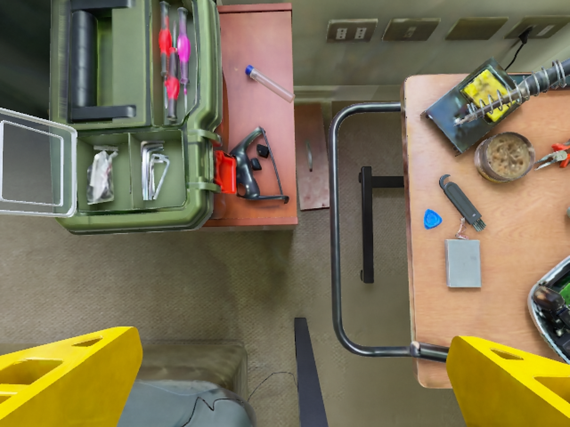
The vector from the soldering iron stand at (460, 108) to the surface at (258, 108) has a length of 325 millimeters.
Along the camera's viewing axis, the soldering iron stand at (460, 108) is 385 millimeters out.
Given the surface at (70, 349) and the red precision screwdriver at (172, 93), the farther one from the lens is the red precision screwdriver at (172, 93).
distance from the surface at (166, 126) to the grey battery pack at (464, 269) is roughly 407 millimeters
A string stretched from the surface at (62, 87) to the red precision screwdriver at (172, 93) would measure 127 millimeters.
